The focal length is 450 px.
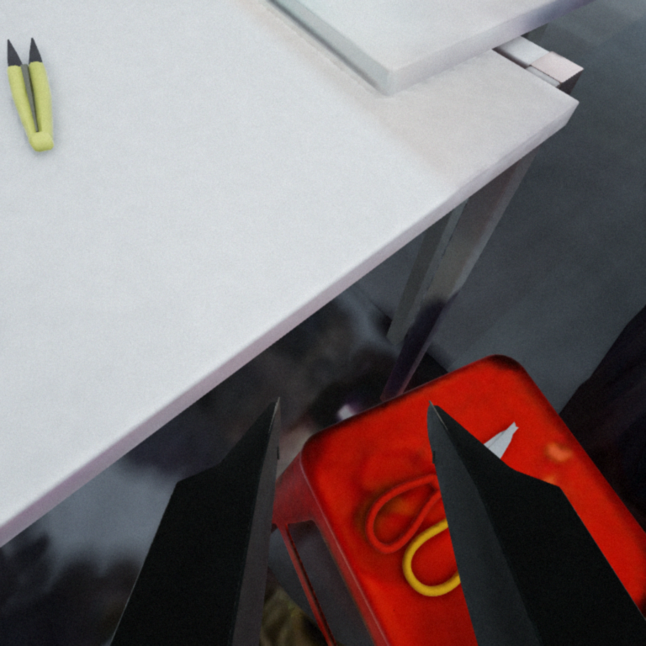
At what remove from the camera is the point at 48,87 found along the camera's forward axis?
25.8cm

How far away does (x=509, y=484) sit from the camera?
67 mm

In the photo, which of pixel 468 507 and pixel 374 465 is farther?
pixel 374 465

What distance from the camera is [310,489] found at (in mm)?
450

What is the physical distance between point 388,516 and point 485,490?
392 mm

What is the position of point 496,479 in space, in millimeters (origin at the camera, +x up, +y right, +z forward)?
(-24, 27, 69)

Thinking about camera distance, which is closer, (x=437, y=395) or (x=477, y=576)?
(x=477, y=576)

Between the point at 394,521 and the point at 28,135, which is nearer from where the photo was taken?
the point at 28,135

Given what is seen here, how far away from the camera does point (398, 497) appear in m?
0.43

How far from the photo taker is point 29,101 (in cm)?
24.6

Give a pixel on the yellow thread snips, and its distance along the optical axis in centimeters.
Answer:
[26,99], 24.8 centimeters

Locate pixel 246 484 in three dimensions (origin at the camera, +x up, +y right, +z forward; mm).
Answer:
(-24, -11, 67)

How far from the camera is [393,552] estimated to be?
1.339ft

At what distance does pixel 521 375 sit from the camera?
0.50 metres

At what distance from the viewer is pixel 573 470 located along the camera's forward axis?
1.483 ft

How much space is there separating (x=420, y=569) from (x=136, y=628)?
0.42 meters

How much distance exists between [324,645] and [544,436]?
0.44 metres
